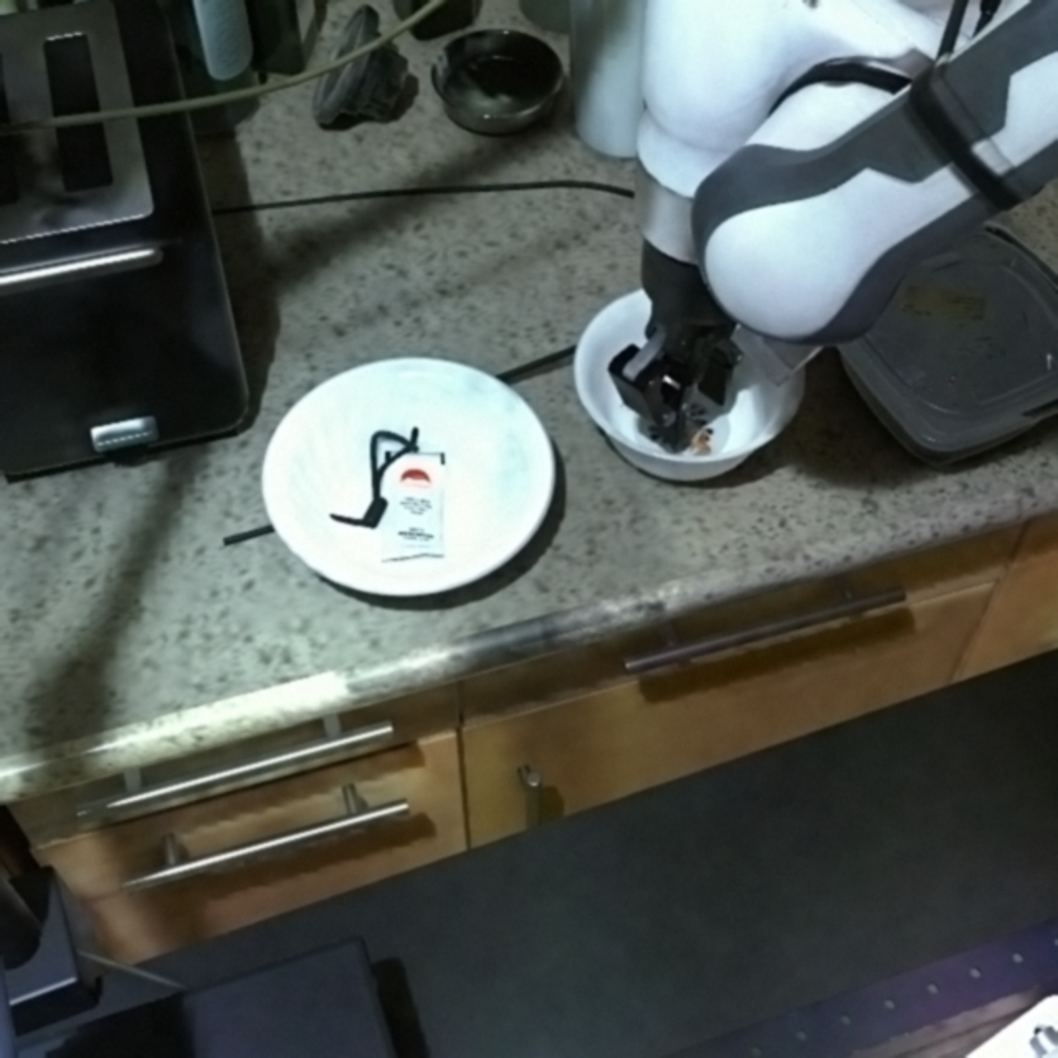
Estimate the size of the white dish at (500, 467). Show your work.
Actual size ≈ 18.1 cm
Edge pixels: (261, 476), (555, 476)
Size in pixels = 555 - 261 = 294 px
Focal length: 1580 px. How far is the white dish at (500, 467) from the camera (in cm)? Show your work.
Distance from the camera = focal length × actual size / size in pixels = 1580 × 18.1 / 294 = 97.3 cm
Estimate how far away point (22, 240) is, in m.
0.90
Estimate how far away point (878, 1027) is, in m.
0.83
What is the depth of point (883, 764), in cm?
92.5
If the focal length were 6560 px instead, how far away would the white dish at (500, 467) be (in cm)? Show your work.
Distance from the camera = focal length × actual size / size in pixels = 6560 × 18.1 / 294 = 403.9 cm
